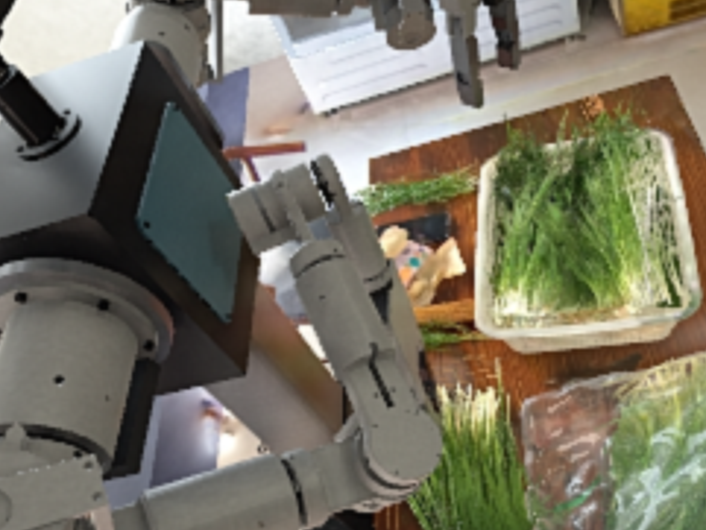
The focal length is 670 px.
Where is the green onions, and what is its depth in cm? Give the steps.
Pixel: (549, 262)
Edge pixels: (492, 222), (670, 209)
Size in the image = sqrt((670 - 492)^2 + (222 - 209)^2) = 178 px
True size ≈ 31.7 cm
Depth = focal length * true size / size in the image = 670 * 31.7 / 178 = 119.3 cm
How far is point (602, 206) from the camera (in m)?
1.16
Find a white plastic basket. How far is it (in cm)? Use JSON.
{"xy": [692, 297], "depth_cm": 101.6}
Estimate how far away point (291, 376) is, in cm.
99.9
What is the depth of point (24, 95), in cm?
64.1
